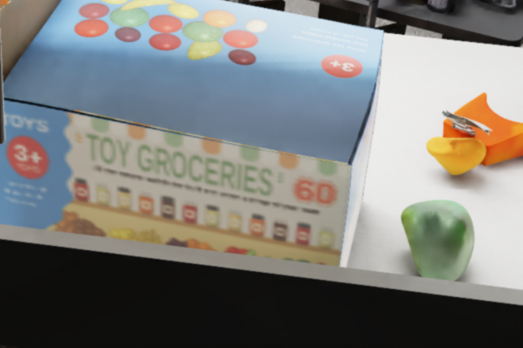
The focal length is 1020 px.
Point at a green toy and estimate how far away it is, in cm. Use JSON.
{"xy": [428, 226], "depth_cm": 85.1}
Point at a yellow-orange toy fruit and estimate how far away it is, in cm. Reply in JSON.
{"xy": [465, 159], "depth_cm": 98.8}
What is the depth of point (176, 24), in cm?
85.2
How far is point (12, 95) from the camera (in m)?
0.769
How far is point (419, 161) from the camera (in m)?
1.032
